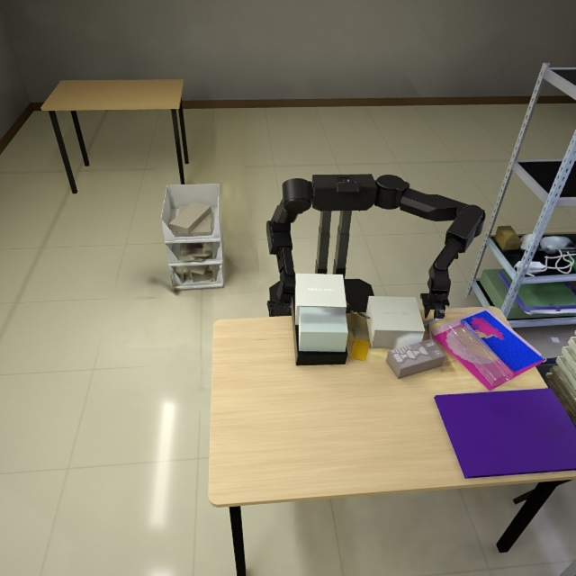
The photo places the pale blue-green box at (x=311, y=337) at a depth of 1.78 m.
The photo places the black box at (x=301, y=355) at a depth of 1.81 m.
The photo places the white box at (x=387, y=330) at a depth of 1.86 m.
The photo places the blue glitter sheet at (x=507, y=346) at a depth of 1.94 m.
